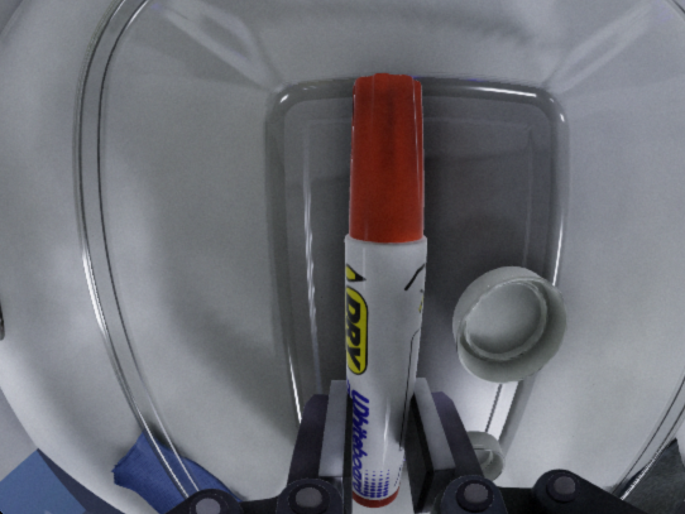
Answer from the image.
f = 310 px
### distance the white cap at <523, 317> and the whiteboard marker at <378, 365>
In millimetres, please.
~46mm

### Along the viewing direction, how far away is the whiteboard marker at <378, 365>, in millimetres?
~68mm

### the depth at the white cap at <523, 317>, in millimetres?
~77mm

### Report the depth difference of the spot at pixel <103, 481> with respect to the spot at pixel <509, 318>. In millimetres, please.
~137mm

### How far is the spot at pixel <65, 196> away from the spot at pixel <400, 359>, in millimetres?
~165mm

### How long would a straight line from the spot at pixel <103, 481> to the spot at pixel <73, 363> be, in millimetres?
~240mm

